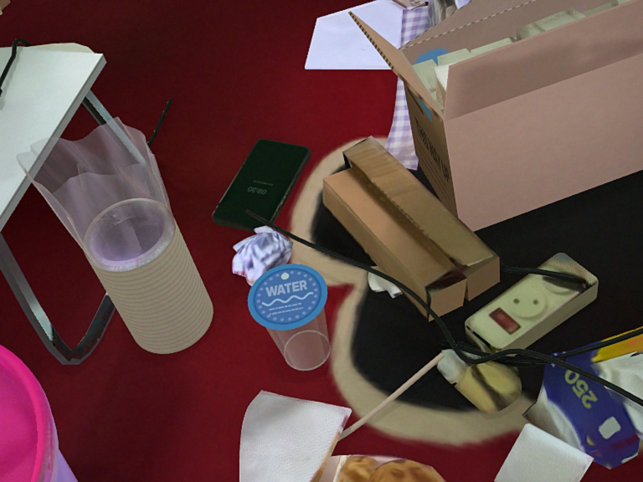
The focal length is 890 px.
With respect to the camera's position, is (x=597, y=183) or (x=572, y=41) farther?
(x=597, y=183)

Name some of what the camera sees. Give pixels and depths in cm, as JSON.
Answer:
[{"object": "brown cardboard container", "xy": [435, 274], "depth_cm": 93.0}, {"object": "phone", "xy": [286, 164], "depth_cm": 112.9}, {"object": "power strip", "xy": [547, 294], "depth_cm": 91.0}, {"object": "white sheet", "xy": [275, 423], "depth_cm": 87.3}]

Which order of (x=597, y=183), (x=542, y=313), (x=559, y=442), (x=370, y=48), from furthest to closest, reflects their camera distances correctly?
(x=370, y=48)
(x=597, y=183)
(x=542, y=313)
(x=559, y=442)

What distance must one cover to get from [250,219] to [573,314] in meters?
0.394

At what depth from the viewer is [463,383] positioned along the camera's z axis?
2.870ft

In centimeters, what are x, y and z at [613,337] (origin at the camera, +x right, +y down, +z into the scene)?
(27.6, 9.1, 84.1)

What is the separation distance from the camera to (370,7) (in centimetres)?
132.3

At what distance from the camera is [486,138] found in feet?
3.014

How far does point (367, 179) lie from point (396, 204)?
0.056m

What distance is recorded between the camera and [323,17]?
132.5 centimetres

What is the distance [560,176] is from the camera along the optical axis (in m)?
0.998

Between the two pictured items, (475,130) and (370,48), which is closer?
(475,130)

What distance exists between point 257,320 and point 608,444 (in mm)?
343

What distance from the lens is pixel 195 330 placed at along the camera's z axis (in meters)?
0.965

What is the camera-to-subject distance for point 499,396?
0.860m

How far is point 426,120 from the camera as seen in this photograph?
96.1cm

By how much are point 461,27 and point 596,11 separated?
0.550ft

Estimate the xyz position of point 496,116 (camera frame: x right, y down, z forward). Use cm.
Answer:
(17.8, -12.6, 90.1)
